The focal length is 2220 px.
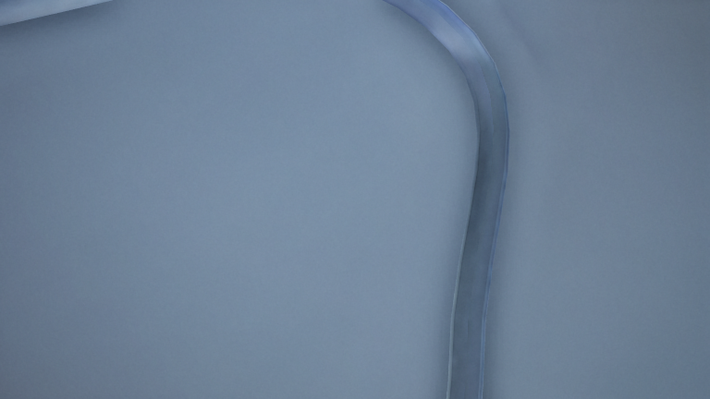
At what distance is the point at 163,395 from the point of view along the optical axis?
1.653ft

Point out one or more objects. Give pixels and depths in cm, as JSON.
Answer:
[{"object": "grey plastic strap", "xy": [470, 308], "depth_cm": 50.1}]

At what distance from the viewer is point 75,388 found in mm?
505

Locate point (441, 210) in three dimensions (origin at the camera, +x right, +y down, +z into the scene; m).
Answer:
(0.020, 0.002, 0.521)

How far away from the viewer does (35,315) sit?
20.23 inches

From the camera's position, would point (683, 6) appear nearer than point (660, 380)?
No

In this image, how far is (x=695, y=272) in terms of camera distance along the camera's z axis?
51.1 cm

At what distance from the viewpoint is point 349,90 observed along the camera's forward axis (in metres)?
0.536

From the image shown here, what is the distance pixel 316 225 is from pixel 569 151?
6.3 cm

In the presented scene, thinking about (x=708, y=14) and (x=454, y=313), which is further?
(x=708, y=14)

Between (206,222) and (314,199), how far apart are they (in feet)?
0.086

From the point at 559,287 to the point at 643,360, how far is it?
0.026 meters

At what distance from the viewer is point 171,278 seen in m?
0.516

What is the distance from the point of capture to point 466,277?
1.658 ft

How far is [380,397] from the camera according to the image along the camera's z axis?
0.501 m

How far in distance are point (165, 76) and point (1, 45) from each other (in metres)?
0.042

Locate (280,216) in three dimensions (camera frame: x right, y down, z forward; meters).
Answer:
(-0.018, 0.004, 0.522)
